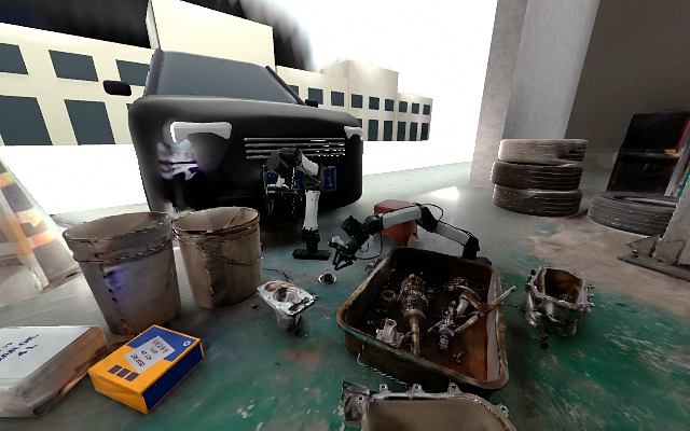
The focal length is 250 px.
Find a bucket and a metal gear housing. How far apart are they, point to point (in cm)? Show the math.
Bucket: pixel (127, 282), depth ~ 73.7 cm
Metal gear housing: pixel (297, 303), depth ~ 76.8 cm
Offset in the image plane ~ 50.5 cm
Depth offset = 76.8 - 73.7 = 3.1 cm
Distance = sqrt(offset in the image plane**2 + depth offset**2) = sqrt(50.5**2 + 3.1**2) = 50.6 cm
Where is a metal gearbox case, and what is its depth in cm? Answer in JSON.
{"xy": [560, 322], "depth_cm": 78.6}
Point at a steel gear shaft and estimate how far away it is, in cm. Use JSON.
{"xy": [413, 301], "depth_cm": 82.5}
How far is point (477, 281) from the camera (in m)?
1.071
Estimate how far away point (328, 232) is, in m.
1.658
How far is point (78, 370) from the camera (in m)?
0.632
